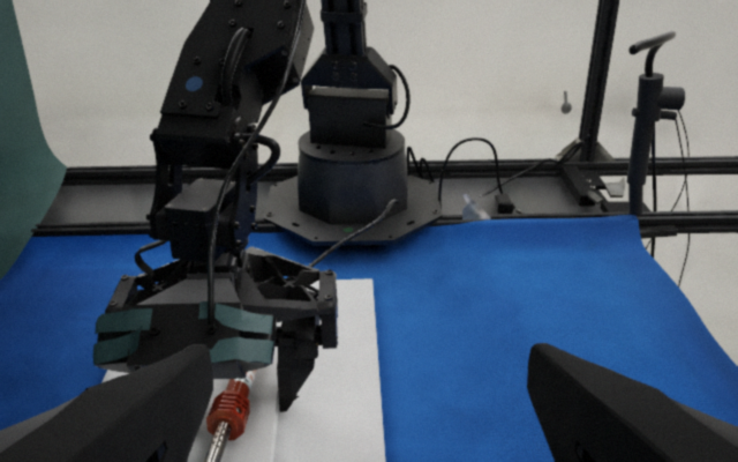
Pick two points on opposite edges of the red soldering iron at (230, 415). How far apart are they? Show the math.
Actual size ≈ 2.6 cm
Edge pixels: (209, 409), (246, 420)
Apparent size = sqrt((246 - 209)^2 + (420 - 409)^2) = 39 px
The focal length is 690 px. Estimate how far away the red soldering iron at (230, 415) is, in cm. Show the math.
Distance from the camera = focal length * actual size / apparent size = 690 * 2.6 / 39 = 46.0 cm
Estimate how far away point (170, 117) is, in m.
0.402
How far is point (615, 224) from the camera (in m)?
0.781
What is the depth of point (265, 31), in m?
0.415
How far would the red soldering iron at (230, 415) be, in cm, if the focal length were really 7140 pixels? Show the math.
Distance from the camera = focal length * actual size / apparent size = 7140 * 2.6 / 39 = 476.0 cm
